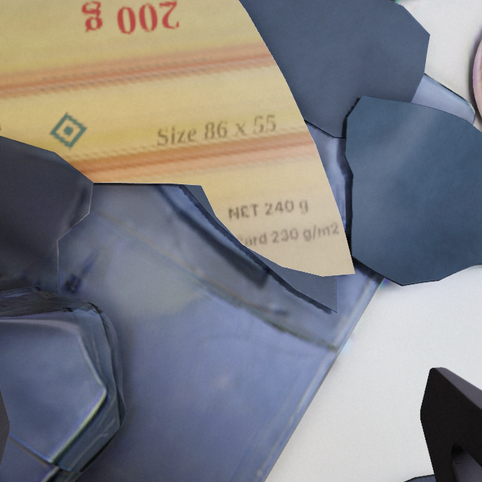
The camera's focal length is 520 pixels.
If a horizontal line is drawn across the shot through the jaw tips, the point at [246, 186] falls above it.
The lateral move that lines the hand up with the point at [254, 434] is 19 mm right.
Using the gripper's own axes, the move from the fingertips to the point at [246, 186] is 15 mm right, 19 mm down and 162 mm forward.
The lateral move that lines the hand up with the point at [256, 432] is 20 mm right.
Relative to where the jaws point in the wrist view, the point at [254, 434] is 122 mm down.
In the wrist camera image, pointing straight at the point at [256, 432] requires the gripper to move down.
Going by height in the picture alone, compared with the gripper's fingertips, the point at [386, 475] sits lower.
